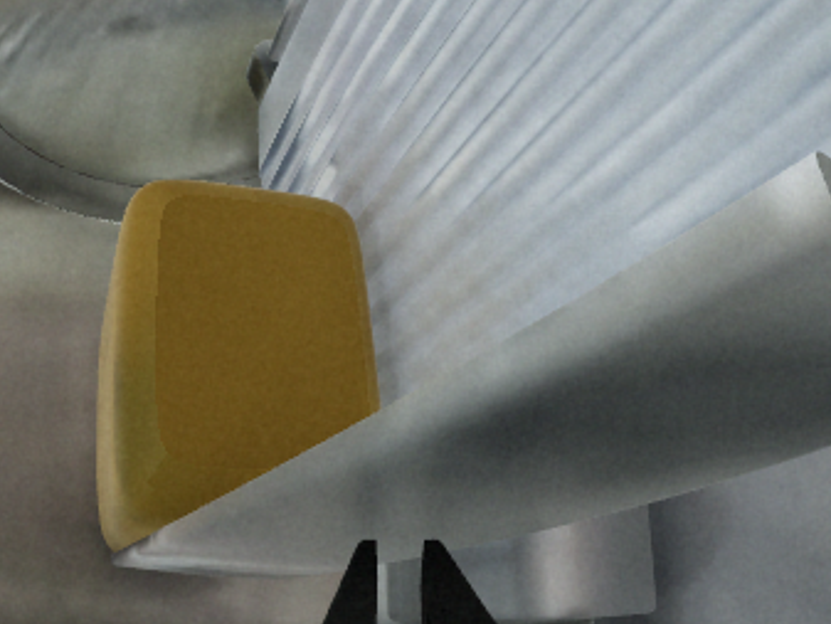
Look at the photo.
gripper lateral delta to the silver deli slicer at x=590, y=201 - Right: 41 mm.
gripper aim correction toward point x=260, y=33 - Left: 77 mm; up: 87 mm.
point x=339, y=240 offset from gripper (L/R) - Left: 16 mm.
remaining fingertip advance to the silver deli slicer at x=590, y=201 - 39 mm.
